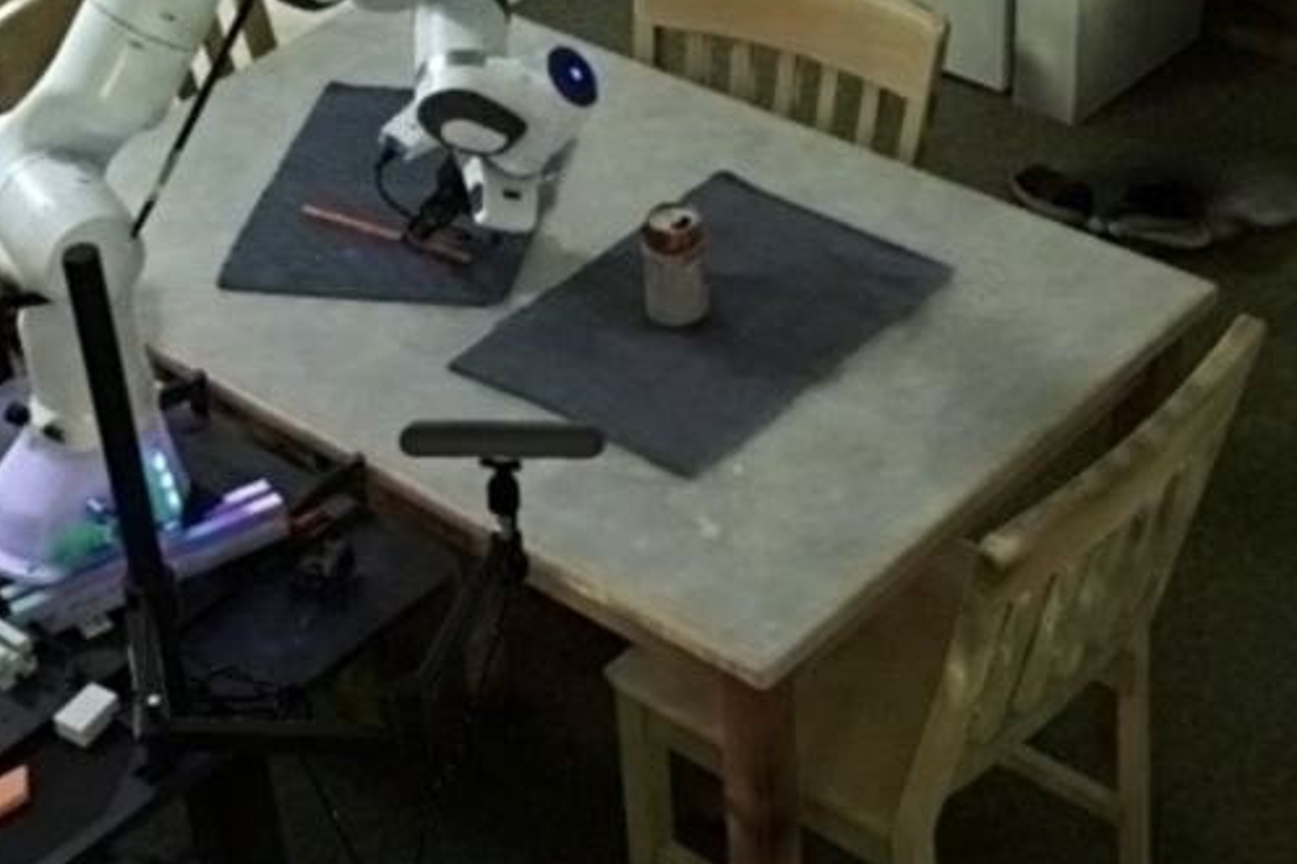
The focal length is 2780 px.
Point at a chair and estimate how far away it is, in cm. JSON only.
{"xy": [909, 703], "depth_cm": 286.7}
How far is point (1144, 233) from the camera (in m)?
4.225
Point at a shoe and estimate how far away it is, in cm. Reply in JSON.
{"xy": [1183, 217], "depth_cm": 419.8}
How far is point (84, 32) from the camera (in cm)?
242.9
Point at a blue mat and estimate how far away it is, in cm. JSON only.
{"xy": [776, 324], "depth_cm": 289.7}
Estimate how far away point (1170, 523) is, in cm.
278.3
